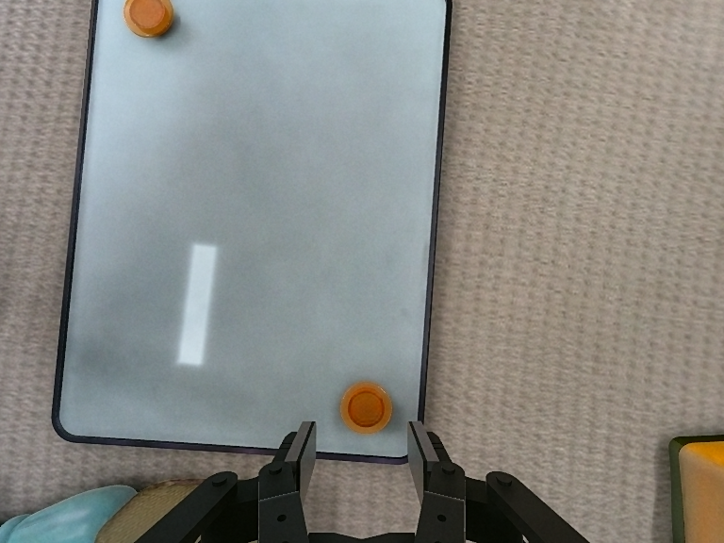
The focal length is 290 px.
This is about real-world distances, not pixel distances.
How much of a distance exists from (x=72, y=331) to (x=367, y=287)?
0.604ft

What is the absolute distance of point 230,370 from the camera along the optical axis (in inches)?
6.93

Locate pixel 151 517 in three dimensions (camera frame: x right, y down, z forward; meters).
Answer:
(-0.110, 0.129, 0.150)

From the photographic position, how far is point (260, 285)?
0.177m

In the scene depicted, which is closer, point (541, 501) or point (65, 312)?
point (541, 501)

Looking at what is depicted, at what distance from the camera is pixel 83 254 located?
0.585 ft

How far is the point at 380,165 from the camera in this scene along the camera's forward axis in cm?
17.9

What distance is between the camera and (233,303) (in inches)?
6.97

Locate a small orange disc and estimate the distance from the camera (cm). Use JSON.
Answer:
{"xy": [364, 398], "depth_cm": 16.7}

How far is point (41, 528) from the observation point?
0.152m

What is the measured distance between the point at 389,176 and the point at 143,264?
0.162m

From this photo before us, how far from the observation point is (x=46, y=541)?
149 mm

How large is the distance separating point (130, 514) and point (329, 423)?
0.365 feet

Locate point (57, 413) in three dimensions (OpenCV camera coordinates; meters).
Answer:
(-0.185, 0.086, 0.174)

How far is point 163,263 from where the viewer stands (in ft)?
0.583

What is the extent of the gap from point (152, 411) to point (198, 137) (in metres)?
0.172

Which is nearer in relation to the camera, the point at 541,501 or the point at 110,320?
the point at 541,501
